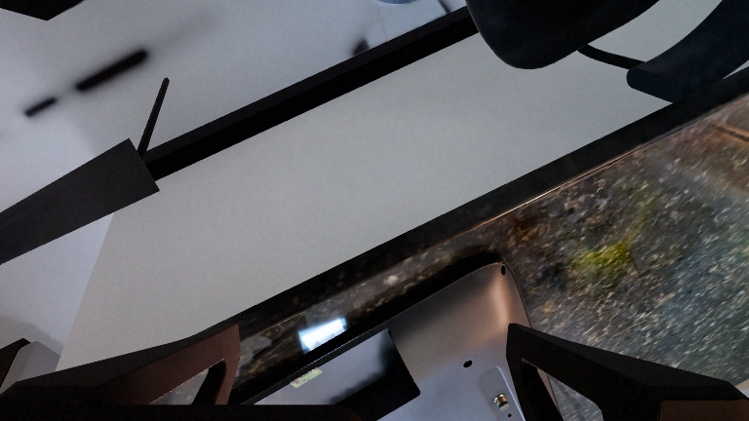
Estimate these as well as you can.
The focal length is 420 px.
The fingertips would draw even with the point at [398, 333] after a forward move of 156 millimetres.
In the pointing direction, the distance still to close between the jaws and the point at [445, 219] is 190 millimetres.
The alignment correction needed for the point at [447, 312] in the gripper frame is 58 millimetres to the right and 78 millimetres down.
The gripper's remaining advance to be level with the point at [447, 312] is 160 millimetres.
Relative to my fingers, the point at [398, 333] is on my right.
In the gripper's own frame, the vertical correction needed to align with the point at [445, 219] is 11 millimetres down.
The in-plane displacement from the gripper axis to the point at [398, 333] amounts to 19 millimetres to the right and 95 millimetres down.
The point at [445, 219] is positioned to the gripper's right.
